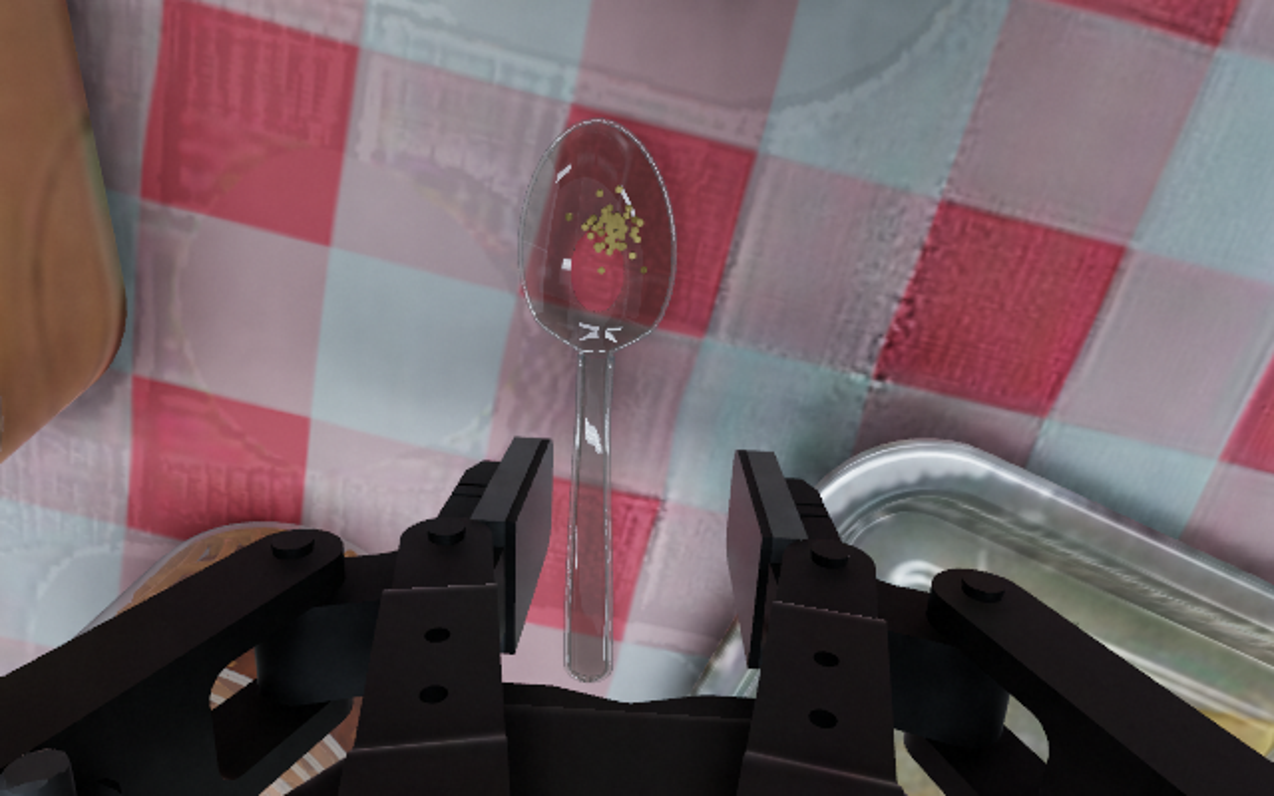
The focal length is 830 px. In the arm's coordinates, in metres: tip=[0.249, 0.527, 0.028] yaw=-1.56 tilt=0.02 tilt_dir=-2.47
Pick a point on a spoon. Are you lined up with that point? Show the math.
Spoon: pixel (578, 178)
Going straight down, the gripper lands at: (642, 423)
Gap right in the picture ≈ -0.016 m
Gap up in the picture ≈ 0.053 m
Picture right, in the arm's axes = (cos(yaw), sin(yaw)) = (cos(-1.56), sin(-1.56)) = (0.011, -1.000)
Picture up, in the arm's axes = (-sin(yaw), cos(yaw)) = (1.000, 0.011)
Move = gap right × picture right + gap up × picture up = -0.016 × (0.011, -1.000) + 0.053 × (1.000, 0.011) = (0.053, 0.017) m
Goal = tip + move = (0.249, 0.527) + (0.053, 0.017) = (0.302, 0.544) m
Length of the move = √(0.053² + 0.017²) = 0.056 m
Lined up (within 0.02 m)? 0.056 ≥ 0.02, so no
